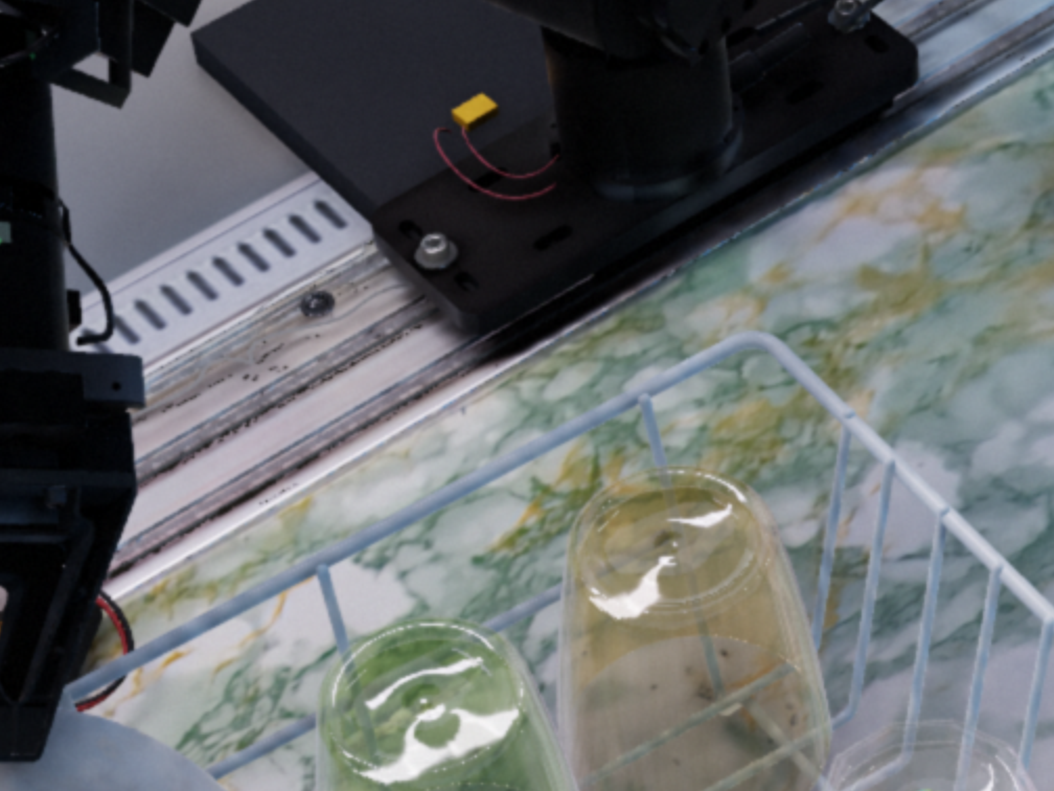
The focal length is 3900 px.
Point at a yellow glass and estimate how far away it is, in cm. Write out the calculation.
Location: (735, 699)
Edge pixels: (556, 684), (810, 627)
Apparent span = √((810 − 556)² + (684 − 627)²) = 260 px
Actual span ≈ 7.6 cm
Depth = focal length × actual span / apparent span = 3900 × 7.6 / 260 = 114.0 cm
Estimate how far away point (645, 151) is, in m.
1.34
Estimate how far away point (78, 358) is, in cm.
101.8
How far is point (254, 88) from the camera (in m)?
1.43
